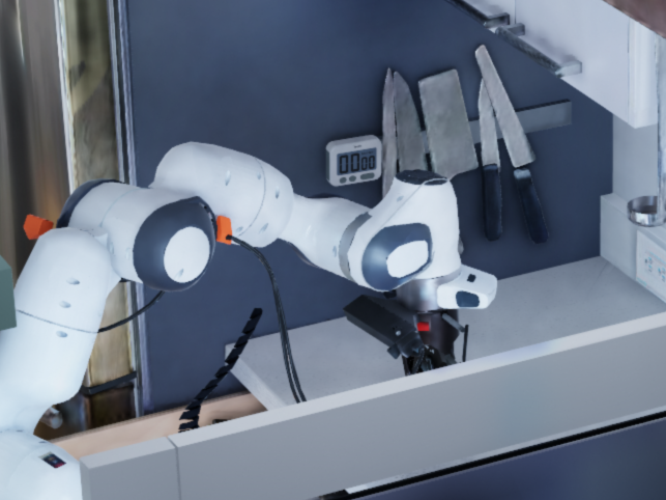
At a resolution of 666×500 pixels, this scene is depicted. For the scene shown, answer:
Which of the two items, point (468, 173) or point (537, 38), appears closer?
point (537, 38)

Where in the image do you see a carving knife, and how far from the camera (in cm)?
(489, 175), 448.4 cm

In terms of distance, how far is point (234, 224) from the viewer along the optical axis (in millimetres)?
3686

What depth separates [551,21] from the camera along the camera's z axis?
3.968 metres

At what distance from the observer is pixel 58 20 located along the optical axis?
4.140m

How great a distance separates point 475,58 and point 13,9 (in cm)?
68.0

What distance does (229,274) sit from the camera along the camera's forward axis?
439.0cm

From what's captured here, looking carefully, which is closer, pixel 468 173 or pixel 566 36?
pixel 566 36

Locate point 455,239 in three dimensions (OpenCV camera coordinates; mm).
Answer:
(159, -14, 3944)

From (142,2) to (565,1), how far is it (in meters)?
0.614

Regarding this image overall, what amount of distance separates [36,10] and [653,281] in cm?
101.4

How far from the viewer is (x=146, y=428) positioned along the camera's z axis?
4372 mm

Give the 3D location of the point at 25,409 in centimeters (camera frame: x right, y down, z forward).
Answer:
(-36.6, 18.9, 360.4)

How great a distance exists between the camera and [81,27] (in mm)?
4156

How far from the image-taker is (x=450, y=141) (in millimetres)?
4439

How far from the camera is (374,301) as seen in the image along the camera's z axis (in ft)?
13.089

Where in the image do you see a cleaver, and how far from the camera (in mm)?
(452,159), 4452 mm

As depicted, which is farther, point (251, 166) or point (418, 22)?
point (418, 22)

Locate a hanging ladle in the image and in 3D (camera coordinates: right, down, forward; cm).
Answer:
(657, 205), at (40.3, -5.5, 377.0)

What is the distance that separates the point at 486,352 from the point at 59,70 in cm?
74.2

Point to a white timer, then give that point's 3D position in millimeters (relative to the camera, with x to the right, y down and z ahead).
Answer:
(350,168), at (25, -117, 4358)
